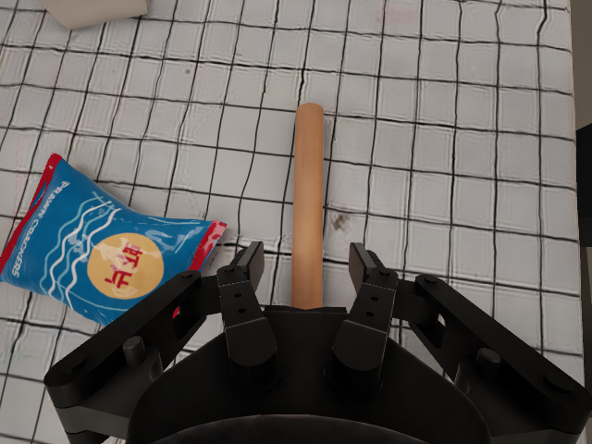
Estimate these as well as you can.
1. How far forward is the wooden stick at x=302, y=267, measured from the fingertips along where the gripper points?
2.6 centimetres from the fingertips.
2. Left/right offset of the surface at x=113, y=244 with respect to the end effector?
That's 14.5 centimetres left.
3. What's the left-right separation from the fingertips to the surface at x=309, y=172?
Estimate: 0.2 centimetres right.
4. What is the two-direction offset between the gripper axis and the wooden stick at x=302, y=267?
You'd move 0.2 centimetres left and 2.2 centimetres down.
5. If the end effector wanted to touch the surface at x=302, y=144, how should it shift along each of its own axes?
It's 0.4 centimetres left, 7.3 centimetres up and 7.1 centimetres forward.
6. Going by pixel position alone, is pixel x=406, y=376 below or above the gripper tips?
In the image, pixel x=406, y=376 is below the gripper tips.
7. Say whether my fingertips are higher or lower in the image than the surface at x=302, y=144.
In the image, the fingertips appear lower than the surface at x=302, y=144.
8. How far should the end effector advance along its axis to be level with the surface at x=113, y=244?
Approx. 1.3 centimetres.
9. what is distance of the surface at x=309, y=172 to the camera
Close to 19.6 centimetres.
